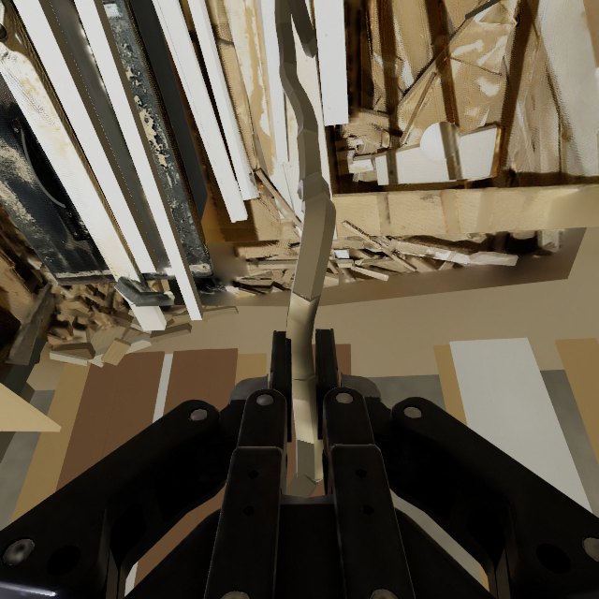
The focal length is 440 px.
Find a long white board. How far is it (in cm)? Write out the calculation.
Pixel: (80, 185)
Edge pixels: (48, 159), (78, 144)
Apparent size = sqrt((78 - 48)^2 + (159 - 144)^2) = 34 px
Real size ≈ 5.3 cm
Depth = focal length * real size / apparent size = 440 * 5.3 / 34 = 68.6 cm
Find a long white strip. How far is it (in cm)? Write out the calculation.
Pixel: (73, 94)
Edge pixels: (78, 138), (102, 127)
Apparent size = sqrt((102 - 78)^2 + (138 - 127)^2) = 26 px
Real size ≈ 3.9 cm
Depth = focal length * real size / apparent size = 440 * 3.9 / 26 = 66.0 cm
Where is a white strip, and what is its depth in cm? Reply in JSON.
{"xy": [189, 57], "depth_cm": 79.1}
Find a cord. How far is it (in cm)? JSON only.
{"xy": [297, 321], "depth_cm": 15.4}
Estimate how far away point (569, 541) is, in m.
0.087
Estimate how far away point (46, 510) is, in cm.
9.4
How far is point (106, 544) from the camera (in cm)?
9.3
